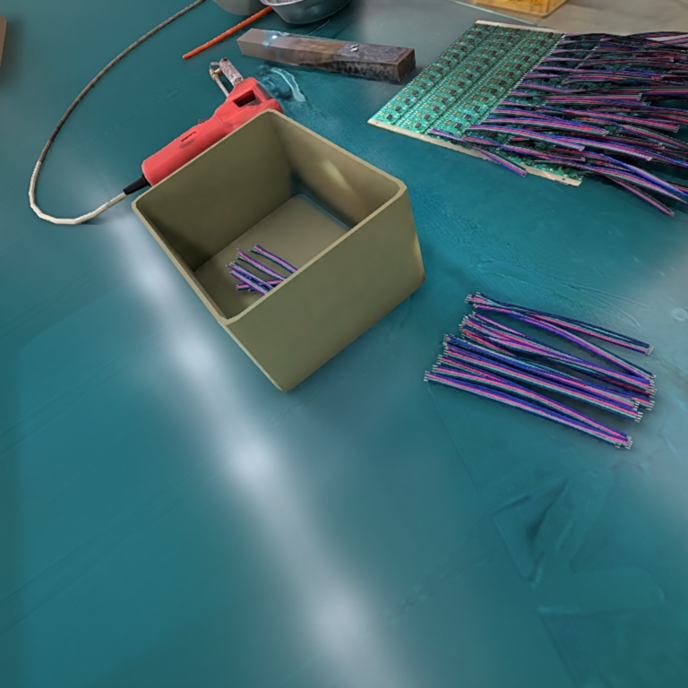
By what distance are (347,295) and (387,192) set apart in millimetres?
62

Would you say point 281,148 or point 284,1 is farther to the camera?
point 284,1

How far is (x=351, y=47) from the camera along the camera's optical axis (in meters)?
0.45

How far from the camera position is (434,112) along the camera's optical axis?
0.38 metres

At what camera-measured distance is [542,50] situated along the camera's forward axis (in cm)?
38.5

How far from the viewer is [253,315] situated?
21.9 cm

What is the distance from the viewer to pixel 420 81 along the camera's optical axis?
411mm

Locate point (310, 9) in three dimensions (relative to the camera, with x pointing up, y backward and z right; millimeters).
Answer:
(392, -522, -39)

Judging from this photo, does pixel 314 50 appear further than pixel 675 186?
Yes

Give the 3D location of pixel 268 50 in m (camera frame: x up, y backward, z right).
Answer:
(0.339, -0.515, -0.088)

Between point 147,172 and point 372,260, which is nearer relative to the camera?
point 372,260

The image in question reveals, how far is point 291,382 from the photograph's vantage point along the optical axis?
0.891 feet

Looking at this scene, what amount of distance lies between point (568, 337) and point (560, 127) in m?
0.17

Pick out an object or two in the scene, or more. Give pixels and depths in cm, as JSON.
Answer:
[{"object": "long rectangular bar", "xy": [324, 55], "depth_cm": 46.0}, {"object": "soldering gun cord", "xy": [33, 180], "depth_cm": 51.9}]

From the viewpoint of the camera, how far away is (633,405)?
20.9 cm

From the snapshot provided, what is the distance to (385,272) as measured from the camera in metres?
0.26

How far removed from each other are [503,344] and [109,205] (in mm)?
388

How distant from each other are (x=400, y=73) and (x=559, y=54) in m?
0.14
